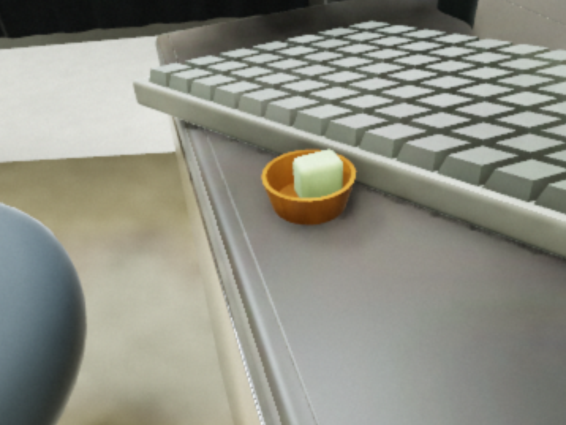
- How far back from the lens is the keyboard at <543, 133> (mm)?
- Approx. 237 mm
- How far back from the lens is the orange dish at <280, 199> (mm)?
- Approx. 230 mm
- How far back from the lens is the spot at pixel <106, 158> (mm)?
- Approx. 1289 mm
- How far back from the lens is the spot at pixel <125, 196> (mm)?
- Approx. 1151 mm
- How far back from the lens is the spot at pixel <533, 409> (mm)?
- Approx. 164 mm
